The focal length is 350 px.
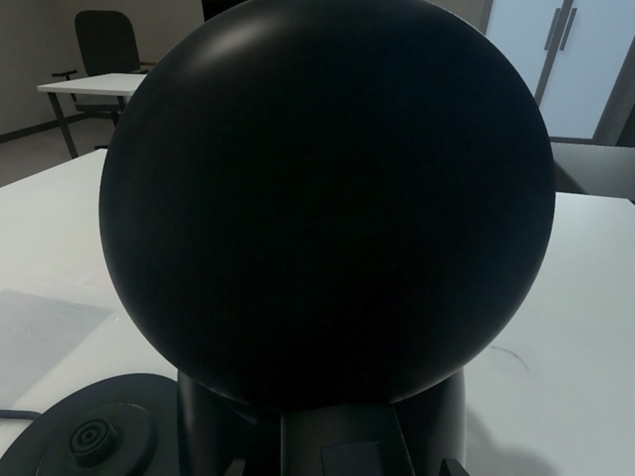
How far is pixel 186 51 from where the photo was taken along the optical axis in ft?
0.229

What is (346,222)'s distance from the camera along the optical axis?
0.074m

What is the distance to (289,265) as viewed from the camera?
0.077 m

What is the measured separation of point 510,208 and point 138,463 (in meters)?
0.304

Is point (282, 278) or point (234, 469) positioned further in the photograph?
point (234, 469)

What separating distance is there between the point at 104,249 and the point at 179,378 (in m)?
0.076

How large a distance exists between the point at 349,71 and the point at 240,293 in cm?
5.1

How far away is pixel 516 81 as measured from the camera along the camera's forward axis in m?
0.078

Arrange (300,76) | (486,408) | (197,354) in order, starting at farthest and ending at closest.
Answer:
(486,408) → (197,354) → (300,76)

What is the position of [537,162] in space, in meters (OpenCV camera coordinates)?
(0.050, -0.017, 0.081)

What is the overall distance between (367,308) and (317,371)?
2.3 centimetres

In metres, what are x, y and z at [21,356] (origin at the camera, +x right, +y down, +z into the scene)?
(-0.313, 0.126, 0.372)

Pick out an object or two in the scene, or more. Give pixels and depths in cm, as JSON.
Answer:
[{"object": "black power cord", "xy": [27, 413], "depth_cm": 31.0}]

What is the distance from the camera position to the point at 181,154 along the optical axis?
0.071m

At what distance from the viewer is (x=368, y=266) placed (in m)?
0.078

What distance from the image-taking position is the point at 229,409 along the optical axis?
114 millimetres

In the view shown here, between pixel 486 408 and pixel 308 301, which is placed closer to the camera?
pixel 308 301

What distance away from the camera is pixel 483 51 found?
0.244 ft
